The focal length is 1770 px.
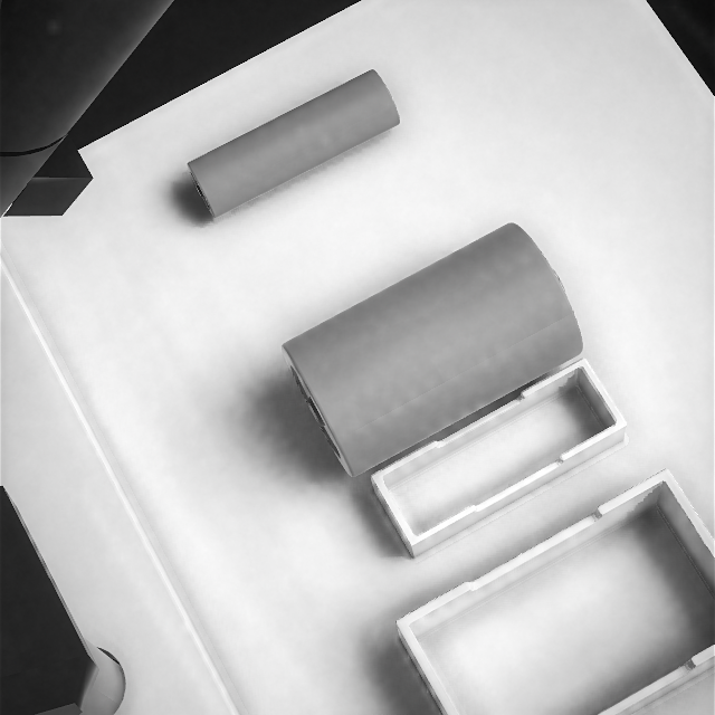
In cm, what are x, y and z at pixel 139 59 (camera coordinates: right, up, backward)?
(-5.5, 7.4, -44.3)

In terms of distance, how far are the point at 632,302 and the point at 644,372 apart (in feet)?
0.056

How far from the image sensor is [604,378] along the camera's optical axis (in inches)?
15.70

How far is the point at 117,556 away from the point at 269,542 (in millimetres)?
34

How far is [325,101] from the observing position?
41.2 cm

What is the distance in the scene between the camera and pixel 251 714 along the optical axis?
38.1 cm

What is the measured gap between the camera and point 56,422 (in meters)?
0.392

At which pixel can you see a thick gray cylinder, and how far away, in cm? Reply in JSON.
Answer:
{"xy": [383, 341], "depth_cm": 37.1}

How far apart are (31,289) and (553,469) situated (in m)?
0.130

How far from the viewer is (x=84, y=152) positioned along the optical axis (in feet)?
1.406

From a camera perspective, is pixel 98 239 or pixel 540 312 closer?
pixel 540 312

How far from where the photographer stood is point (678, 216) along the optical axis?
0.410 metres

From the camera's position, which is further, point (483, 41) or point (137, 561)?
point (483, 41)

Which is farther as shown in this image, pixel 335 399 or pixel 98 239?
pixel 98 239

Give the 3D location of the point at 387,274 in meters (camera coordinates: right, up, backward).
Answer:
(0.007, 0.019, -0.411)

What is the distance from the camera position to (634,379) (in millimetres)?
398

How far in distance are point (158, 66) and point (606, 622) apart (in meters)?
0.177

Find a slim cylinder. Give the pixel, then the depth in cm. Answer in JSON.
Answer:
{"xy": [305, 139], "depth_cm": 41.0}

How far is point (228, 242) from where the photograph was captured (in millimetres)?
417
